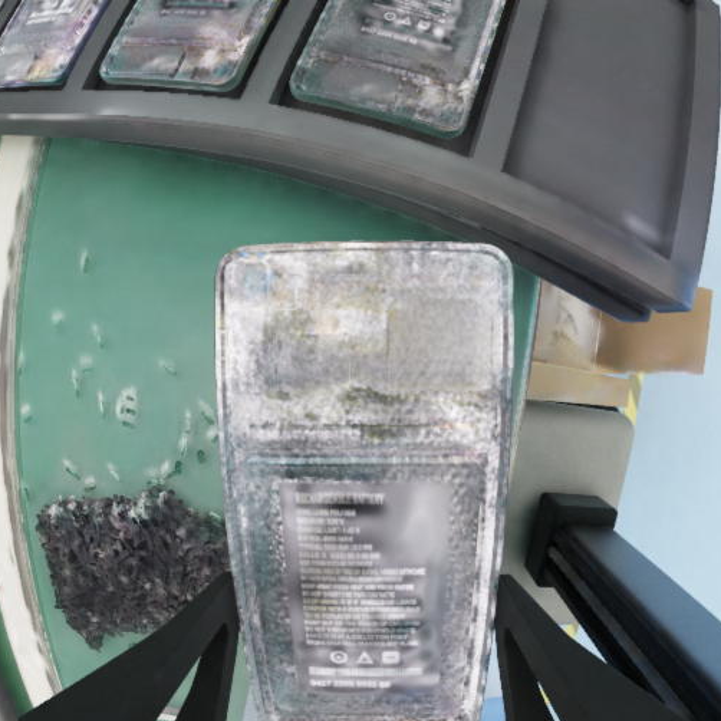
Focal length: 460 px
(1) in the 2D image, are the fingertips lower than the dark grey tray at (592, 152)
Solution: Yes.
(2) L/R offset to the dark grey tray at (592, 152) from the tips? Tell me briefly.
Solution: Roughly 97 millimetres right for the dark grey tray at (592, 152).
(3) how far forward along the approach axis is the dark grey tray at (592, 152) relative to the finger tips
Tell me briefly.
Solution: Roughly 117 millimetres ahead of the tips.
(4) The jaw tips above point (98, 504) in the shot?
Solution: No.
